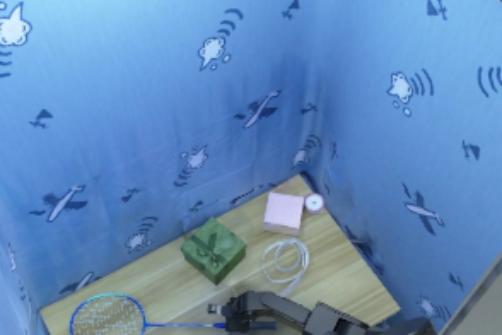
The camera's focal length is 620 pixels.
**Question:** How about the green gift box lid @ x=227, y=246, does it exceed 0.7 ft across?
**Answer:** nope

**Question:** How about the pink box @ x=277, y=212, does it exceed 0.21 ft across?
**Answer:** yep

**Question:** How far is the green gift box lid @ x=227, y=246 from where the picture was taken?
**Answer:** From the viewpoint of this photo, the green gift box lid @ x=227, y=246 is 6.6 ft away.

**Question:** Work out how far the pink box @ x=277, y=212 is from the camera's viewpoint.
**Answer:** In camera coordinates, the pink box @ x=277, y=212 has a depth of 7.0 ft.

